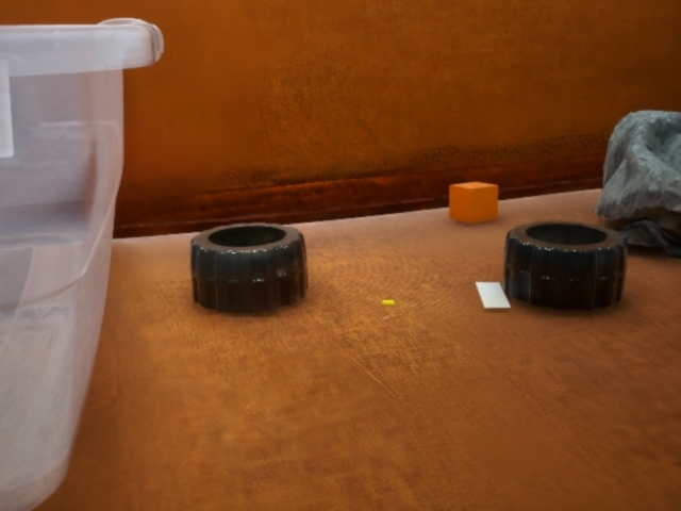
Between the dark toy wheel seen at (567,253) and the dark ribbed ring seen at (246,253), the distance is 15.3 centimeters.
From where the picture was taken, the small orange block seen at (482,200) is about 51.4 centimeters away.
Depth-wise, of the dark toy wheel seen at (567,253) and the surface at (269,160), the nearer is the dark toy wheel seen at (567,253).
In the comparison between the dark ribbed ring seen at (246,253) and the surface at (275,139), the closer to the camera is the dark ribbed ring seen at (246,253).
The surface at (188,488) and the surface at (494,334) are 16.0 centimeters apart.
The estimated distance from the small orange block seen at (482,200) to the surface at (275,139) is 16.1 centimeters.
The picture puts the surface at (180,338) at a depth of 33.8 centimeters.
